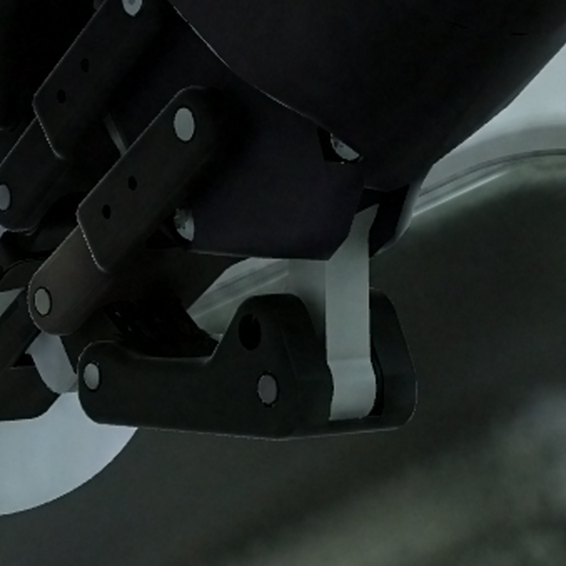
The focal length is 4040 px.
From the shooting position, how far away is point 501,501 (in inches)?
39.35

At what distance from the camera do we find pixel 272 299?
65.3 cm

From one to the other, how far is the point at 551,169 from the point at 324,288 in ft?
0.877

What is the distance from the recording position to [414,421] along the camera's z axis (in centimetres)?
98.4

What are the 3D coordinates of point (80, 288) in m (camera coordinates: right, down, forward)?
(-0.035, 0.001, 0.691)

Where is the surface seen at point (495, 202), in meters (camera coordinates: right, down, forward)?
(0.048, -0.018, 0.913)

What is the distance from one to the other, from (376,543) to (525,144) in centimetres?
13.0

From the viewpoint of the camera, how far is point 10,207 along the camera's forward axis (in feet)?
2.321

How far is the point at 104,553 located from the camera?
95.5cm

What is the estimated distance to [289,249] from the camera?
65.3cm

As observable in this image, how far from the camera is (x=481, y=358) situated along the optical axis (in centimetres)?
97.6

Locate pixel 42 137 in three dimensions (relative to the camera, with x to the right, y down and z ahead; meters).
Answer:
(-0.042, -0.025, 0.699)

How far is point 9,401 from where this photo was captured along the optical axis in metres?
0.734

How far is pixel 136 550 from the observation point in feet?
3.156

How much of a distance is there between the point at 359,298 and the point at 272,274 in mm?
238

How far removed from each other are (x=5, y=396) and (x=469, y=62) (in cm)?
14.5
